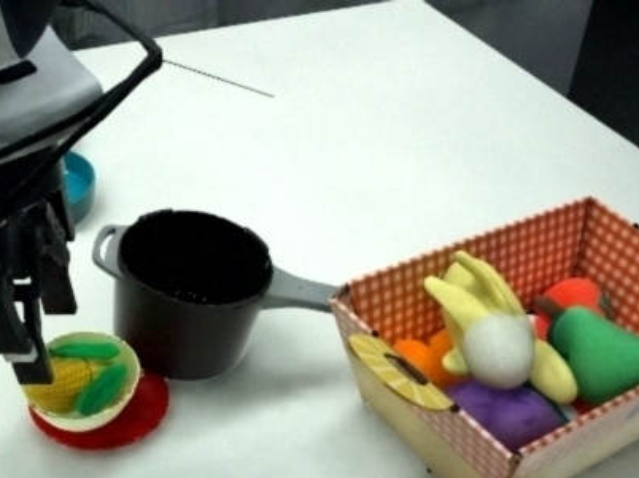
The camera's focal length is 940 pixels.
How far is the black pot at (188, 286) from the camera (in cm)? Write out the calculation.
Physical span ~ 12.2 cm
Edges: (196, 211), (240, 360)
Span in pixels = sqrt((240 - 196)**2 + (360 - 211)**2) = 155 px
Depth = focal length * physical span / span in pixels = 940 * 12.2 / 155 = 74.0 cm
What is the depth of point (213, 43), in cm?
115.8
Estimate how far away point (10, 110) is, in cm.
42.7
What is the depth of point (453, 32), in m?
1.234
